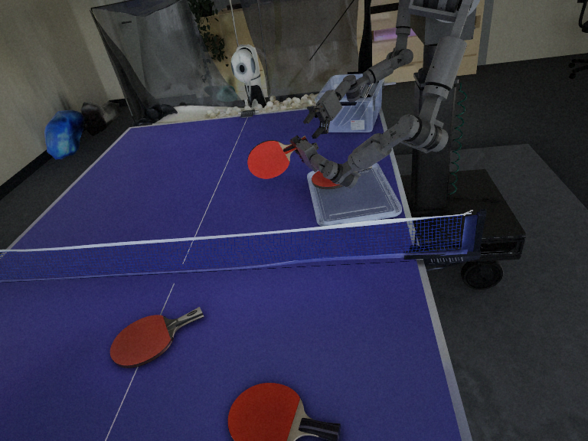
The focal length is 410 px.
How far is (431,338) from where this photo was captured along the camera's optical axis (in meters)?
0.98

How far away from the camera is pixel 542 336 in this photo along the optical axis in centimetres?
178.5

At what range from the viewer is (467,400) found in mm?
1599

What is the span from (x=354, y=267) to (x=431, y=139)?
424 millimetres

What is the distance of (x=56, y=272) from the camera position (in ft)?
4.60

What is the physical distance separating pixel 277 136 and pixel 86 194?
94.7 cm

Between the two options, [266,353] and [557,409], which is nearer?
[266,353]

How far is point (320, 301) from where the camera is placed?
1.13 meters

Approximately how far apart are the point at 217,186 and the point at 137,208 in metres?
0.34

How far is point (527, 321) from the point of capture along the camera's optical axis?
1.86 meters

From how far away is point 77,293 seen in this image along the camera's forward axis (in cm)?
129.7

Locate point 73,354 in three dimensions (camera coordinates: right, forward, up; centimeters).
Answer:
(-59.3, 109.6, -36.0)

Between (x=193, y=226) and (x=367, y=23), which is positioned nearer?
(x=193, y=226)

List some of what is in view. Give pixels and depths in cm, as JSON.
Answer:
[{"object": "red paddle", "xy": [275, 405], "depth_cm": 88.2}, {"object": "ping pong net", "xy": [438, 256], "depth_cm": 119.8}, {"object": "table tennis paddle", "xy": [262, 155], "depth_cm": 161.2}, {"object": "black ball catch net", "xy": [162, 51], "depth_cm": 250.6}, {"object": "white machine", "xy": [244, 69], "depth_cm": 233.4}]

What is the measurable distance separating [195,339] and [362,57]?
70.44 inches

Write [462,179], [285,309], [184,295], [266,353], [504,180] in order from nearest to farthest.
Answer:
[266,353] → [285,309] → [184,295] → [462,179] → [504,180]

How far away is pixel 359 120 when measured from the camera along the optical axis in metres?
1.95

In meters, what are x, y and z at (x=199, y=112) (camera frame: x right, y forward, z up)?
(-0.625, 2.693, 0.717)
